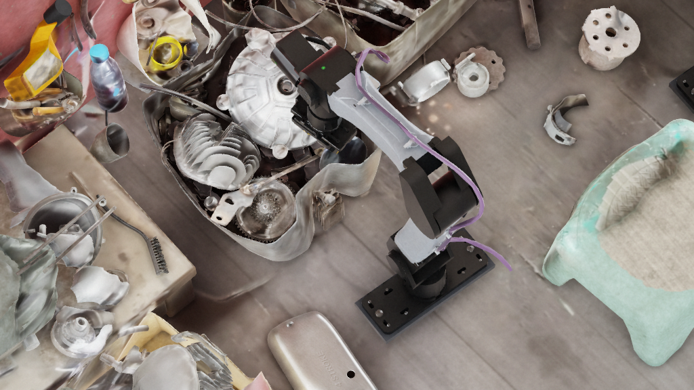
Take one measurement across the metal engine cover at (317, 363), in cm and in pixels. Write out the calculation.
True span ≈ 10.3 cm
Edges: (290, 383), (346, 344)
Span in pixels = √((346 − 290)² + (383 − 344)²) = 68 px
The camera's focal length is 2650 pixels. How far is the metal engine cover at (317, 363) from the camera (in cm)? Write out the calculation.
Depth = focal length × true span / span in pixels = 2650 × 10.3 / 68 = 401.4 cm
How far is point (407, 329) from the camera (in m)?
4.077
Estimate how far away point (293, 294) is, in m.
4.106
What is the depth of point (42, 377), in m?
3.933
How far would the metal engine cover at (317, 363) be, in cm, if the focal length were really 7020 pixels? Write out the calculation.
Depth = focal length × true span / span in pixels = 7020 × 10.3 / 68 = 1063.3 cm
